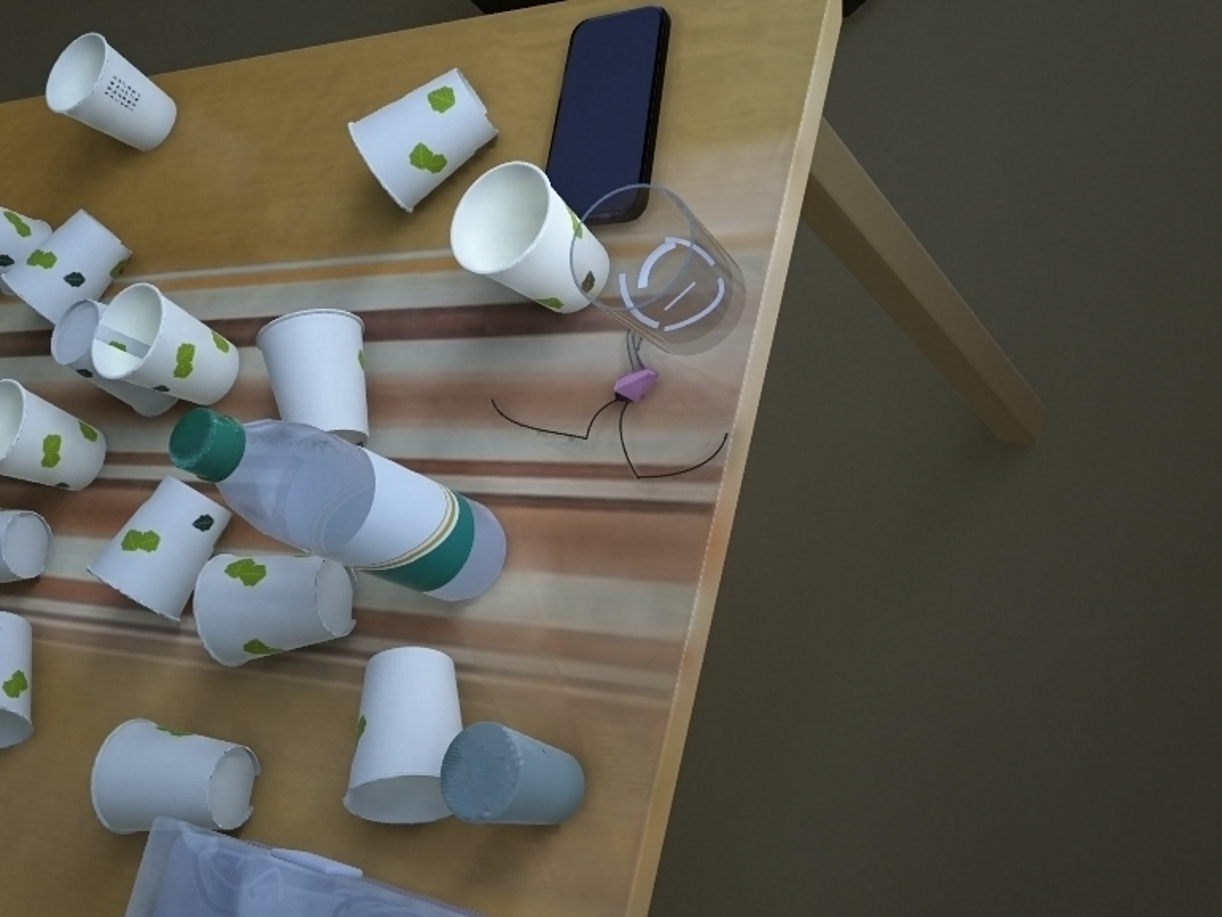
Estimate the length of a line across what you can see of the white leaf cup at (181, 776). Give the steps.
Physical size ~ 9.9 cm
Edges: (91, 776), (254, 776)
Apparent size = 254 - 91 = 163 px
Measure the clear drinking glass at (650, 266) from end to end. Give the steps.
Physical size ~ 10.7 cm
Edges: (591, 207), (723, 339)
Apparent size = sqrt((723 - 591)**2 + (339 - 207)**2) = 187 px
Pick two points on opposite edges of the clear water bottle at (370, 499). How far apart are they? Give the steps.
Physical size ~ 6.3 cm
Edges: (341, 564), (388, 459)
Apparent size = sqrt((388 - 341)**2 + (564 - 459)**2) = 115 px
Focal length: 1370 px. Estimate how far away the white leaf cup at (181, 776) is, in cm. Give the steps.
Depth = focal length * physical size / apparent size = 1370 * 9.9 / 163 = 83.2 cm
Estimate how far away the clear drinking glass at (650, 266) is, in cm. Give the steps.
Depth = focal length * physical size / apparent size = 1370 * 10.7 / 187 = 78.4 cm
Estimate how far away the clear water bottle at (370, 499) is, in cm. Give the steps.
Depth = focal length * physical size / apparent size = 1370 * 6.3 / 115 = 75.1 cm
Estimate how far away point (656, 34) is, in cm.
89.2
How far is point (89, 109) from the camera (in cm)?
111.0
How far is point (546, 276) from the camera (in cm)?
82.0
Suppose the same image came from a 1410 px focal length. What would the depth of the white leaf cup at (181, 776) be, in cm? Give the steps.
Depth = focal length * physical size / apparent size = 1410 * 9.9 / 163 = 85.6 cm
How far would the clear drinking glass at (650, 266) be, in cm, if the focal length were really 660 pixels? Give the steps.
Depth = focal length * physical size / apparent size = 660 * 10.7 / 187 = 37.8 cm
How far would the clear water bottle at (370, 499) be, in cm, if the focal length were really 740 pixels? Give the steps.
Depth = focal length * physical size / apparent size = 740 * 6.3 / 115 = 40.5 cm
